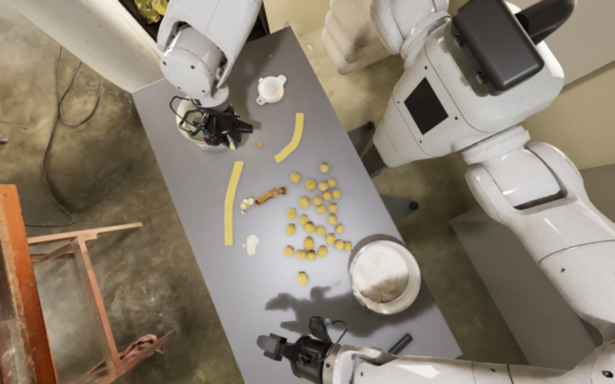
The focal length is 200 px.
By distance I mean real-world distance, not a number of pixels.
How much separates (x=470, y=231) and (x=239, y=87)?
1.729 m

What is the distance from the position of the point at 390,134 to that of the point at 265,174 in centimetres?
41.7

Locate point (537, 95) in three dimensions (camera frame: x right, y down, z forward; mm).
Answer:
(356, -150, 306)

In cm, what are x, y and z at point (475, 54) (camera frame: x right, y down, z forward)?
(21.7, -17.7, 25.5)

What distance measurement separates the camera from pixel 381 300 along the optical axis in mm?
597

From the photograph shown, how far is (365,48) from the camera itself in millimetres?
1494

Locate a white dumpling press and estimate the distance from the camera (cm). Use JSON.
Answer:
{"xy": [271, 87], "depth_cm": 72.2}

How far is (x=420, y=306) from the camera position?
2.072ft

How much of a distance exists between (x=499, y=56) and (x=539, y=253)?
0.905 ft

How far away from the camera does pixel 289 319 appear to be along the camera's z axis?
62.7 cm

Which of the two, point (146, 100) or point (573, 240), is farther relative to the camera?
point (146, 100)

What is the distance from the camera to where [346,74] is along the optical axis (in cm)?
175.8

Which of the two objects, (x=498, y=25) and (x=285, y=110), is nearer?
(x=498, y=25)

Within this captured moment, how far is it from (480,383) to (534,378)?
0.056 metres

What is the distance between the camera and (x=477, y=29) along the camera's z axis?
0.247m

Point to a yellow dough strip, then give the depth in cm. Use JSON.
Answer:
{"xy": [296, 132], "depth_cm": 70.4}

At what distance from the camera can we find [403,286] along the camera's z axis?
0.602 meters

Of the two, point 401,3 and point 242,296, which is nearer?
point 401,3

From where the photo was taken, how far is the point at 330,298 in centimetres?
63.5
